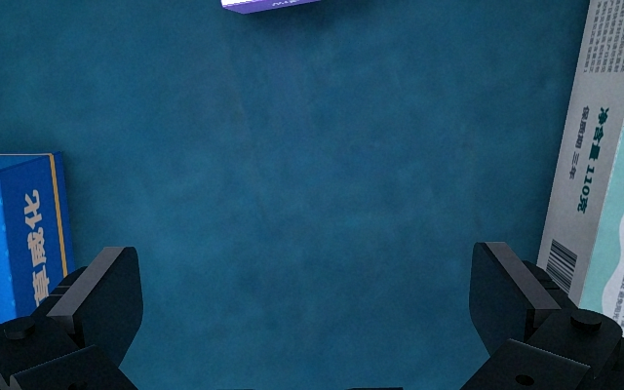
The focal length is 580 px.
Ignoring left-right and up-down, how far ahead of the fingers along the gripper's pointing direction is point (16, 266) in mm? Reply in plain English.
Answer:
The axial distance from the jaws to point (16, 266) is 43 millimetres.
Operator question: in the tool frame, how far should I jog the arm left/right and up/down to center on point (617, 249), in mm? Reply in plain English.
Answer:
Aligning the claw with point (617, 249) in the tool frame takes 109 millimetres to the right and 14 millimetres down.
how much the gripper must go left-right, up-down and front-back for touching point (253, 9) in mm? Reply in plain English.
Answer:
To land the fingertips on point (253, 9), translate the gripper 19 millimetres to the left, 66 millimetres up and 84 millimetres forward.
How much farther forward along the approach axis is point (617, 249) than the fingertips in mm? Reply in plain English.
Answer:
Along where the gripper points, the separation between its tips and point (617, 249) is 46 millimetres.
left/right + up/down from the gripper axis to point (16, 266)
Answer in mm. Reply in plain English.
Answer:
The sideways and vertical offset from the gripper's axis to point (16, 266) is 100 millimetres to the left and 19 millimetres down.
